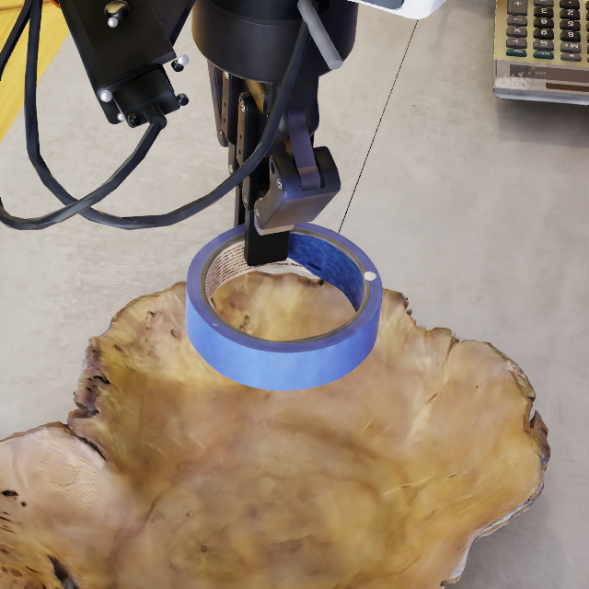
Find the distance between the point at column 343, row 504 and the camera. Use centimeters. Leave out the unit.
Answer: 88.3
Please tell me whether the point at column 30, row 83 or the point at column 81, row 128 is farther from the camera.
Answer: point at column 81, row 128
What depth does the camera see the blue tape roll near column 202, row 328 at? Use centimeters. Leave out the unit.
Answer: 84.1
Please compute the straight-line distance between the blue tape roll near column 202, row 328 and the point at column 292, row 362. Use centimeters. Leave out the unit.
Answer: 4.7
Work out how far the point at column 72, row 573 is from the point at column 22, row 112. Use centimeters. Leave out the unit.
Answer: 39.3
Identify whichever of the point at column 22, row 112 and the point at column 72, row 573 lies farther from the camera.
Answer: point at column 22, row 112
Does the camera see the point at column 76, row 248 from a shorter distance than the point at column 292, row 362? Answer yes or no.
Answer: No.
